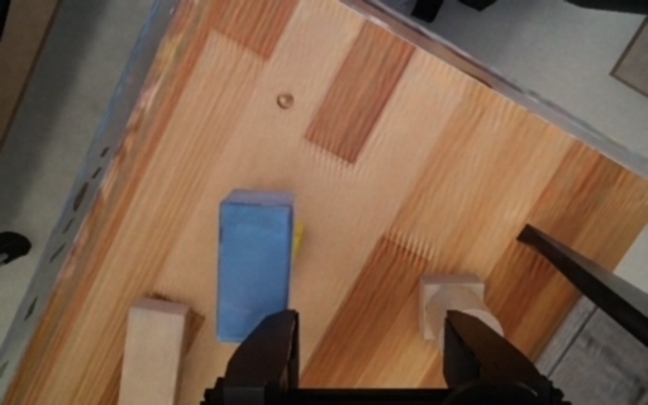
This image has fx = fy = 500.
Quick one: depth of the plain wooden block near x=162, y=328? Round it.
25 centimetres

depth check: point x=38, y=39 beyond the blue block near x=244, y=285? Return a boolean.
True

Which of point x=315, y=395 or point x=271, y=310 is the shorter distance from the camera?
Point x=315, y=395

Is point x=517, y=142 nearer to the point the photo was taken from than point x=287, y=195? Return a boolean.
False

